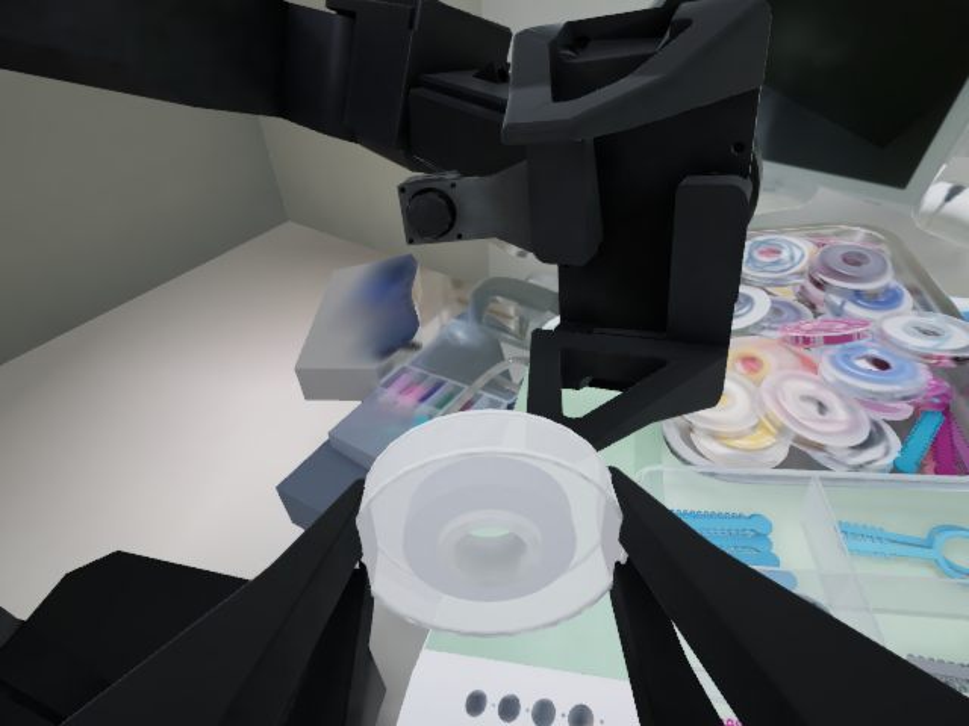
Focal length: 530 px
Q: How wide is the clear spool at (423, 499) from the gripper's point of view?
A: ~4.5 centimetres
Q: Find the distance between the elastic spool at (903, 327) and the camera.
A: ~33.5 centimetres
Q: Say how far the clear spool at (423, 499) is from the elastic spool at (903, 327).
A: ~37.0 centimetres
